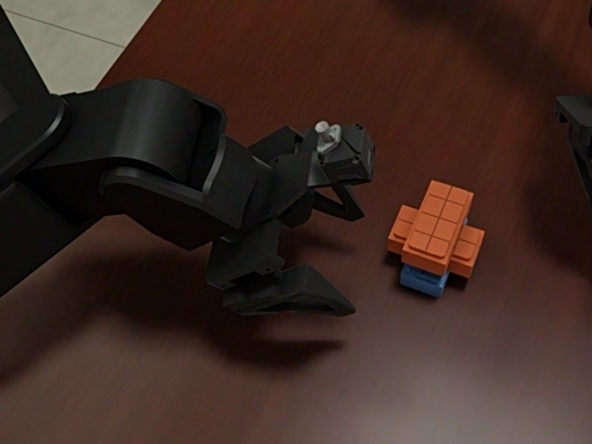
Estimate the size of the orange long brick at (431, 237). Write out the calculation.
True size ≈ 6.5 cm
Edge pixels: (420, 268), (452, 186)
Apparent size = √((452 − 420)² + (268 − 186)²) = 88 px
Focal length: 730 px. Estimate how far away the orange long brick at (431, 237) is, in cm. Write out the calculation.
Depth = focal length × true size / apparent size = 730 × 6.5 / 88 = 53.9 cm
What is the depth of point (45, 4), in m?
1.91
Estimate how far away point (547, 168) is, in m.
0.60
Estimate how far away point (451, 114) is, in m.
0.65
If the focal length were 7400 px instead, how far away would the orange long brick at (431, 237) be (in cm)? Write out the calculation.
Depth = focal length × true size / apparent size = 7400 × 6.5 / 88 = 546.6 cm
